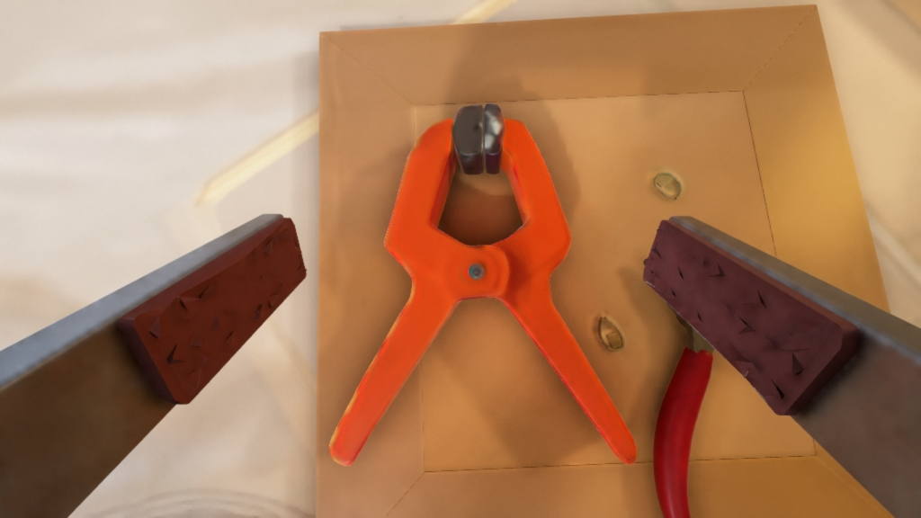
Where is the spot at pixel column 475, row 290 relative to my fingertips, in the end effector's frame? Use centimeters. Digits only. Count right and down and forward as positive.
0.2, 3.4, 3.3

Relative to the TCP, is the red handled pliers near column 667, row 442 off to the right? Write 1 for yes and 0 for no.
1

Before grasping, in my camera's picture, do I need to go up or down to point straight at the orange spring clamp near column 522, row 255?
down

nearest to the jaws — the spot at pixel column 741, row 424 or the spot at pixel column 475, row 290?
spot at pixel column 475, row 290

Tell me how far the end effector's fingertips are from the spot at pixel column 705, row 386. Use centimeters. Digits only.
12.5

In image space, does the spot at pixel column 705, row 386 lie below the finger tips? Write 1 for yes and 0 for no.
1

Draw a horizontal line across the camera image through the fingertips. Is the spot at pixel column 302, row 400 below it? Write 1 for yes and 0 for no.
1

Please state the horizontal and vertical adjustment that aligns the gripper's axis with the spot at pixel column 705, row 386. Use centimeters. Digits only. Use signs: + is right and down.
9.9, 7.3

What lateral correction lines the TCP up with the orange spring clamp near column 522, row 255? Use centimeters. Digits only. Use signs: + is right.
2.1

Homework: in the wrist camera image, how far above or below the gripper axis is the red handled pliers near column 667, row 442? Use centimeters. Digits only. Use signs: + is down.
9.2

